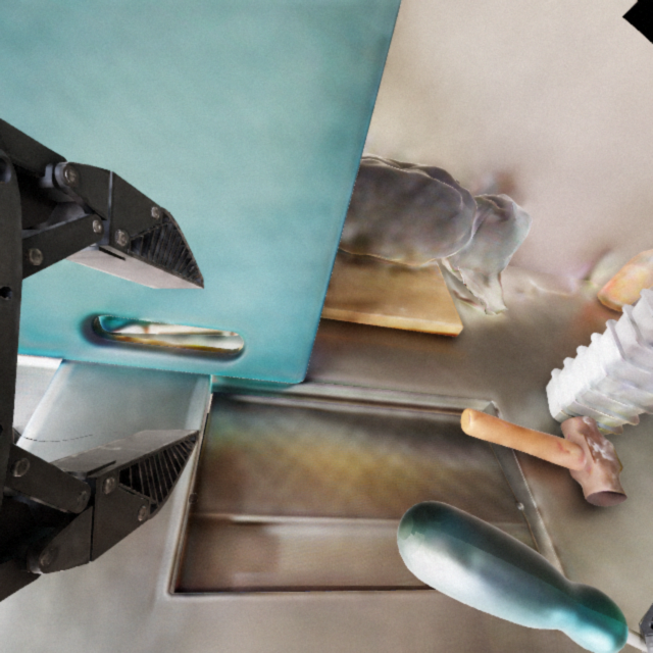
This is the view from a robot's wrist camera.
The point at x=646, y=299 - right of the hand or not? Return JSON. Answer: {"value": true}
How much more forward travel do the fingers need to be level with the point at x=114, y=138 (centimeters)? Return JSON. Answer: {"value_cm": 3.2}
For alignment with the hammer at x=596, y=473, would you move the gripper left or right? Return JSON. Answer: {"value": "right"}
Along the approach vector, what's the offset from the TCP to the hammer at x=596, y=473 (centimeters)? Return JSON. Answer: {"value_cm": 19.6}
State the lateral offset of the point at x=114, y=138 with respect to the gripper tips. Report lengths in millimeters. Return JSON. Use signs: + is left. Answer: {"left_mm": 66}
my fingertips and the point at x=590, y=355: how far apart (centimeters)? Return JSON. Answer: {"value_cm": 40.2}
